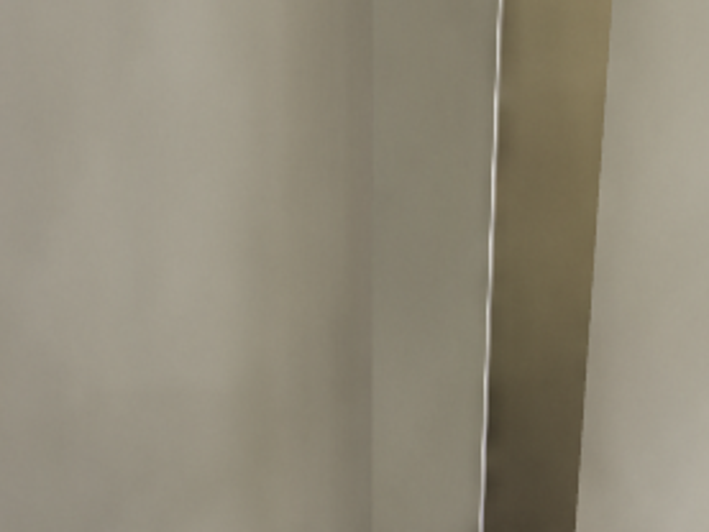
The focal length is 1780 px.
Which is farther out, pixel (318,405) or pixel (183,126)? pixel (318,405)
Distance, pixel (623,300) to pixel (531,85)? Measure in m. 0.079 m
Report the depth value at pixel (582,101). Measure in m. 0.124 m
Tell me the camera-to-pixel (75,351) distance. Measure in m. 0.142 m
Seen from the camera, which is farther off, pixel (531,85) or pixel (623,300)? pixel (623,300)
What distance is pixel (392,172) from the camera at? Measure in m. 0.127 m
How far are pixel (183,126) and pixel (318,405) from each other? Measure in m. 0.034 m
